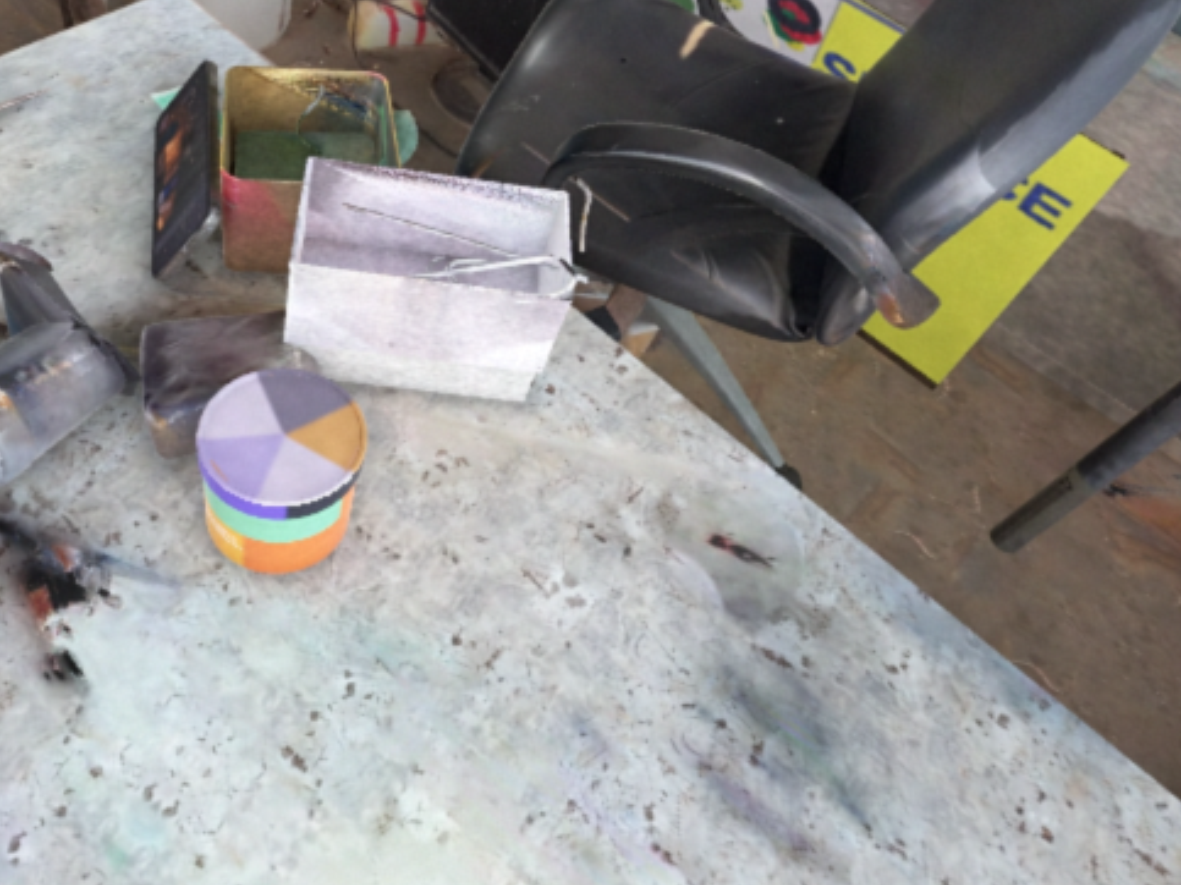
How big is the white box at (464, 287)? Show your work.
Actual span ≈ 17.6 cm
Endpoints: (288, 263), (571, 302)
Span in the image = √((571 − 288)² + (302 − 263)²) = 286 px
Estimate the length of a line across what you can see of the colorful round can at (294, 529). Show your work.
Actual span ≈ 8.1 cm
Endpoints: (208, 525), (344, 532)
Span in the image = √((344 − 208)² + (532 − 525)²) = 136 px
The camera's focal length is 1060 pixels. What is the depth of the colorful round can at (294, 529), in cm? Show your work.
Depth = focal length × actual span ÷ span in the image = 1060 × 8.1 ÷ 136 = 63.1 cm
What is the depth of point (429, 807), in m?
0.58
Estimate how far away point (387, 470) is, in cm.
70.3
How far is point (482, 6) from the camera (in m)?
2.13
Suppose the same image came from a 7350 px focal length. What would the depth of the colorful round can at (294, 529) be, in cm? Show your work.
Depth = focal length × actual span ÷ span in the image = 7350 × 8.1 ÷ 136 = 437.8 cm
